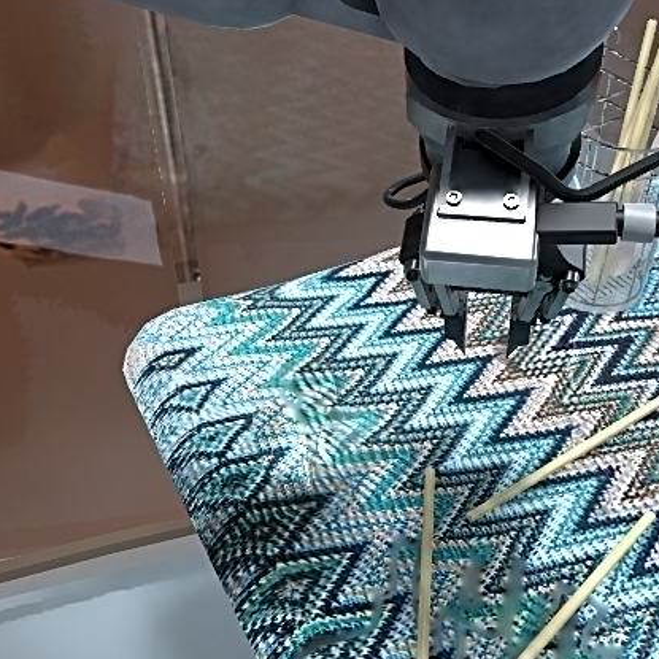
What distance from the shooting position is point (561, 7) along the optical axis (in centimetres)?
28.4

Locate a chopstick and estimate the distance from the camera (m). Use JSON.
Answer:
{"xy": [424, 650], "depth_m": 0.519}

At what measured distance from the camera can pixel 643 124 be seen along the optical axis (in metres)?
0.678

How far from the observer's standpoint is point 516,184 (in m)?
0.333

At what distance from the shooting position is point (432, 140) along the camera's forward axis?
1.210ft

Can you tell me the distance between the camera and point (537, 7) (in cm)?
28.3

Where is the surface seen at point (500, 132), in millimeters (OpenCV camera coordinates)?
(62, -71, 337)

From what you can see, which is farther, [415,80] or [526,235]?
[415,80]

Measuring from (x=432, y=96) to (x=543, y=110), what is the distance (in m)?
0.041

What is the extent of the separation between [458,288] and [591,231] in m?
0.175

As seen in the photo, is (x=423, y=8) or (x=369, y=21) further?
(x=369, y=21)

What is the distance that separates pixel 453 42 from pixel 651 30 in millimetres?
431

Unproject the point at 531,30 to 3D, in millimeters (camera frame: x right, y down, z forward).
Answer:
(62, -93, 290)

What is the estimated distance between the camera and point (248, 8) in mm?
330

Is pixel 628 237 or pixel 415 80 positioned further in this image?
pixel 415 80

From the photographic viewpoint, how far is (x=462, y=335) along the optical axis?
1.783ft

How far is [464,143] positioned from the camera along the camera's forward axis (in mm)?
345

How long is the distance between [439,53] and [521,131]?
0.153 ft
